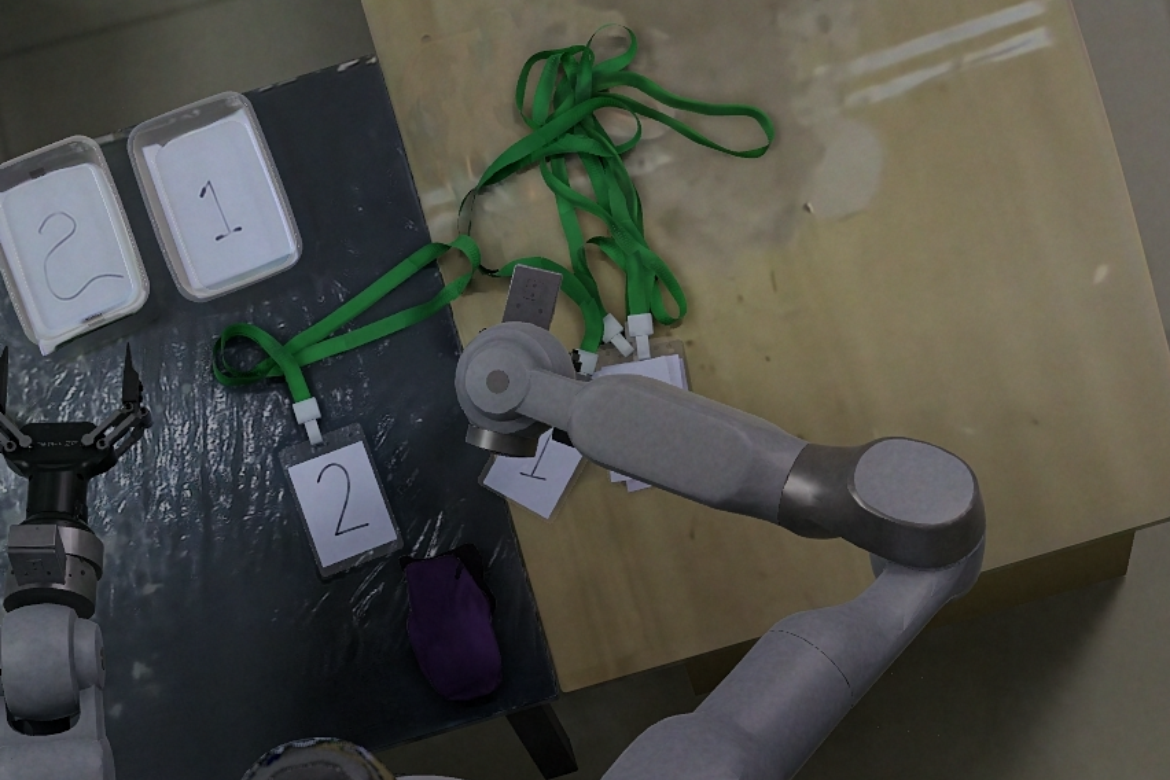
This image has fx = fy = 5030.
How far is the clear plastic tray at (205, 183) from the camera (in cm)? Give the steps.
True span ≈ 16.8 cm
Opposite edges: (180, 107), (247, 285)
Span in the image = √((247 - 180)² + (285 - 107)²) = 190 px
Depth = focal length · true span / span in the image = 5030 · 16.8 / 190 = 444.8 cm
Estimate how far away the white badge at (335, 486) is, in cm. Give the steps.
True span ≈ 15.2 cm
Opposite edges: (304, 400), (363, 562)
Span in the image = √((363 - 304)² + (562 - 400)²) = 172 px
Depth = focal length · true span / span in the image = 5030 · 15.2 / 172 = 444.5 cm
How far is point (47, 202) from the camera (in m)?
4.460
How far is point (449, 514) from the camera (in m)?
4.384
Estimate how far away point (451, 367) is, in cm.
441.2
